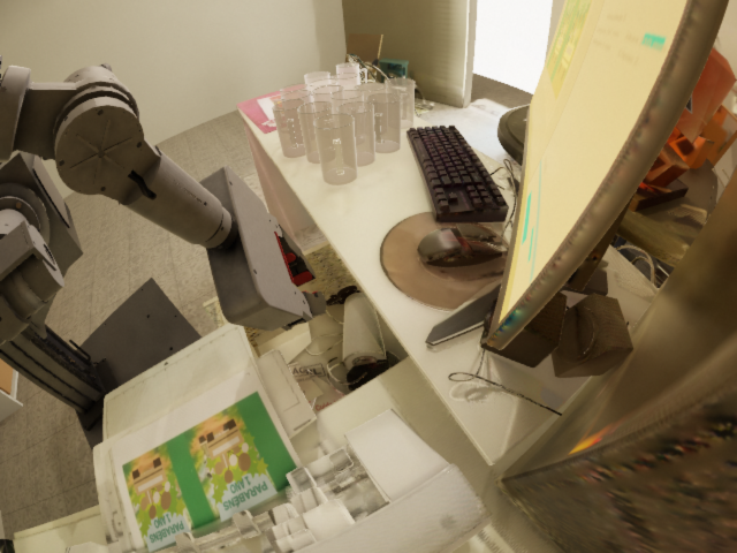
**Question:** Looking at this photo, what's the depth of the spot at pixel (437, 512)? Answer in a sentence.
**Answer:** The camera is 230 millimeters from the spot at pixel (437, 512).

**Question:** How much distance lies between the black keyboard seen at (461, 183) and the white cutting plotter seen at (420, 508), point to point? Answer in a sentence.
**Answer:** My estimate is 509 millimeters.

**Question:** What depth would a depth sensor at the camera report for the monitor seen at (608, 46)? Tell me briefly.
**Answer:** Approximately 117 millimeters.

